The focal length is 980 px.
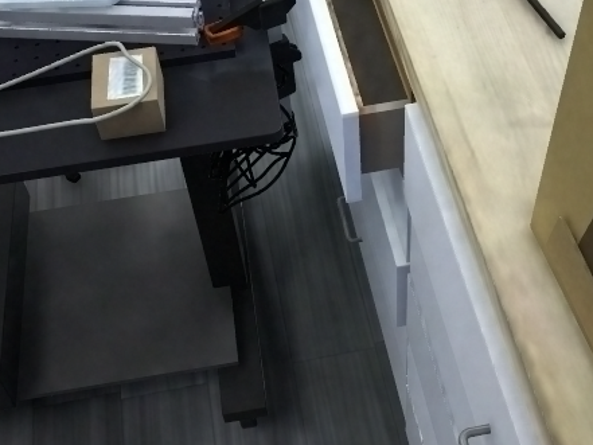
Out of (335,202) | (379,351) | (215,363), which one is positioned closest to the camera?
(215,363)

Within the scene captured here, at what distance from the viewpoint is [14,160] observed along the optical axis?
3.634 ft

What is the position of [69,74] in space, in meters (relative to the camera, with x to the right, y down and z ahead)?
(-0.272, -0.178, 1.177)

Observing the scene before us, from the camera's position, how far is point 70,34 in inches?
47.42

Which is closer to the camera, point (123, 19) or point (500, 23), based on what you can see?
point (500, 23)

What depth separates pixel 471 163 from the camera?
0.870 metres

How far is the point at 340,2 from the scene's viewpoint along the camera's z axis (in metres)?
1.280

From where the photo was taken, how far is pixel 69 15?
3.873 feet

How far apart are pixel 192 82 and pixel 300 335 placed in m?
0.732

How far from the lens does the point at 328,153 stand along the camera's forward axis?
2065mm

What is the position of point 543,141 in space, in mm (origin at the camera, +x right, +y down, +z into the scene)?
(226, -73, 881)

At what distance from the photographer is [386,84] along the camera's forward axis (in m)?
1.172

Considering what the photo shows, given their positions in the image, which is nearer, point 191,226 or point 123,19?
point 123,19

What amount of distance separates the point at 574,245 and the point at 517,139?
0.189m

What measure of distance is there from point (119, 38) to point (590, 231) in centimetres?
70.1

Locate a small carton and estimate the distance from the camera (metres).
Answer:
[129,124], 1.101 metres

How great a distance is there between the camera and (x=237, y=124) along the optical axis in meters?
1.115

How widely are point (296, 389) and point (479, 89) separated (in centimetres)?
90.5
